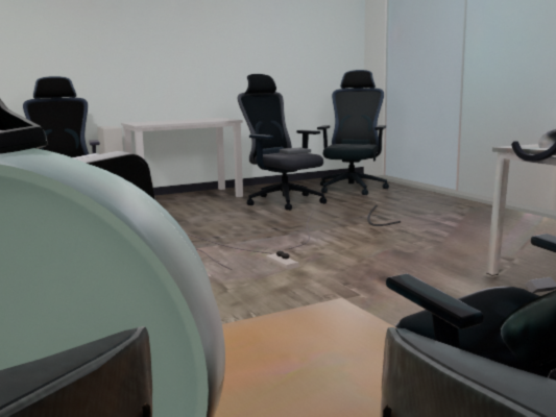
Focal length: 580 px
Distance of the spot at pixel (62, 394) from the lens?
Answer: 4.8 cm
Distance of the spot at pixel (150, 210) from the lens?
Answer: 12.0 cm
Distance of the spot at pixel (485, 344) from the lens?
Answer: 141.7 cm
